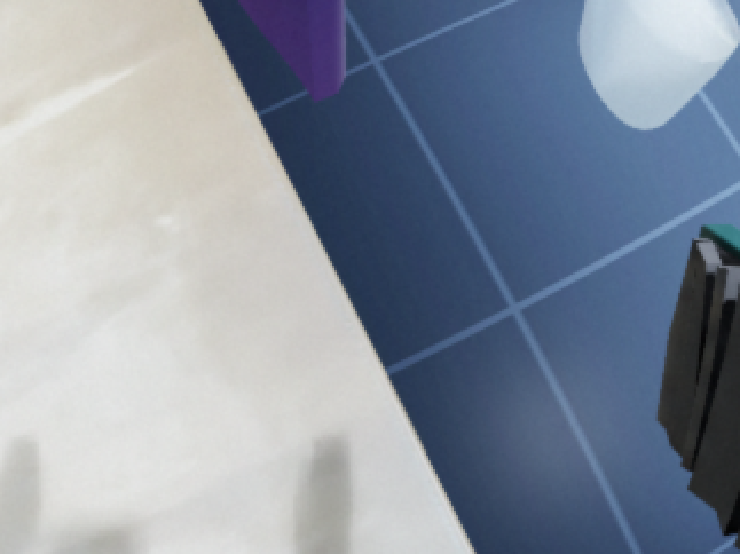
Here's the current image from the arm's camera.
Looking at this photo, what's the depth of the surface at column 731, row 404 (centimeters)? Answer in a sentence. The range from the camera to the surface at column 731, row 404 is 6.7 centimeters.
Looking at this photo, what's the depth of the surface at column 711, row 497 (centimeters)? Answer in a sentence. The range from the camera to the surface at column 711, row 497 is 7.0 centimeters.
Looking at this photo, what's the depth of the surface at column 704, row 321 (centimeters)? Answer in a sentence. The range from the camera to the surface at column 704, row 321 is 7.4 centimeters.
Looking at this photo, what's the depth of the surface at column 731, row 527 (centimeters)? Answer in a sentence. The range from the camera to the surface at column 731, row 527 is 6.7 centimeters.
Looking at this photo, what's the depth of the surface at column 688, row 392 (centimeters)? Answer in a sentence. The range from the camera to the surface at column 688, row 392 is 7.7 centimeters.
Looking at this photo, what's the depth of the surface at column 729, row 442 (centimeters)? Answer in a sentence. The range from the camera to the surface at column 729, row 442 is 6.7 centimeters.
